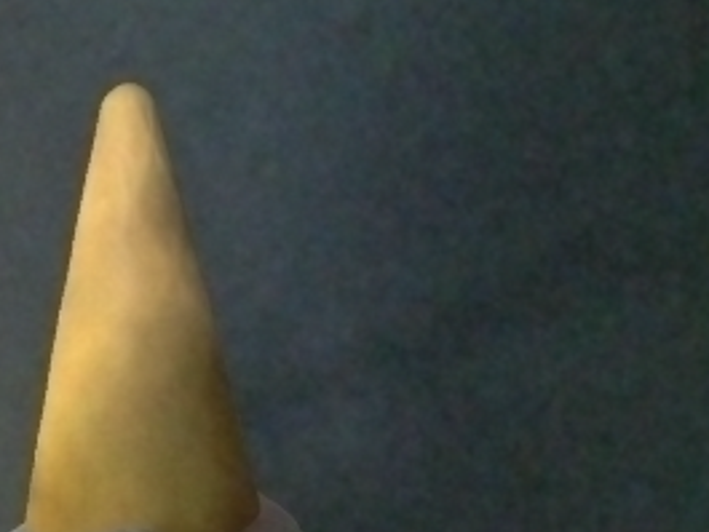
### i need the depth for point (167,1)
0.158 meters.

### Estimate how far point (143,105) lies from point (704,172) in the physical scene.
0.127 meters.

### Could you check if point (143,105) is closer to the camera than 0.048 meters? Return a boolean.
False

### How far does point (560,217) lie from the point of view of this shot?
0.179 meters.

